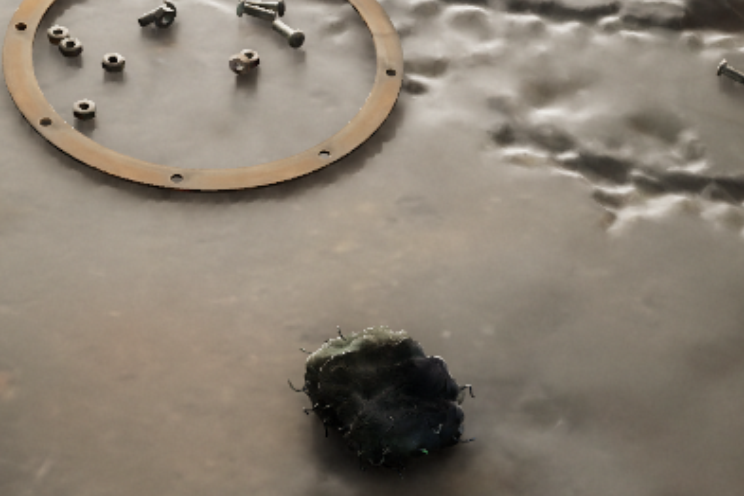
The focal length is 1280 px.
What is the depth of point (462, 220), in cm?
43.4
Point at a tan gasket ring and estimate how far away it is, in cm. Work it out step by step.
Location: (72, 144)
Edges: (2, 62), (403, 62)
Span in the image = 403 - 2 = 401 px
Real span ~ 13.9 cm
Distance from the camera = focal length * real span / span in the image = 1280 * 13.9 / 401 = 44.4 cm
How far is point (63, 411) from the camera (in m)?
0.36
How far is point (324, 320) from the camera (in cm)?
39.8
